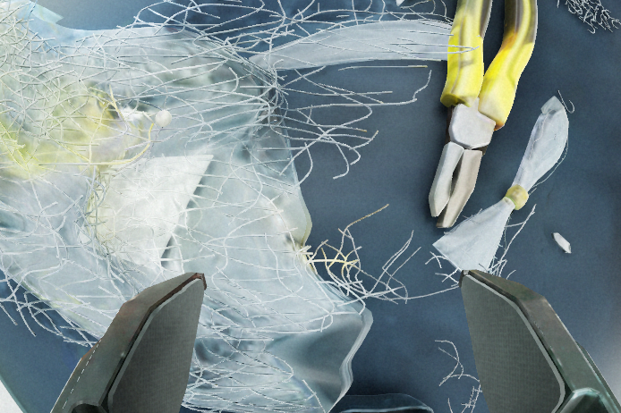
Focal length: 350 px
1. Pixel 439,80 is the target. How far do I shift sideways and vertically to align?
Right 57 mm, up 43 mm
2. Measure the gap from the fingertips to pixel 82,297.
134 mm
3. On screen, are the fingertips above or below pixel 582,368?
Above
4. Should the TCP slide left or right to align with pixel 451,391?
Right
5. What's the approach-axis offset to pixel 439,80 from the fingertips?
113 mm
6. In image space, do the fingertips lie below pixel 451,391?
No
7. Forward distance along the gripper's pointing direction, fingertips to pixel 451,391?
27 mm
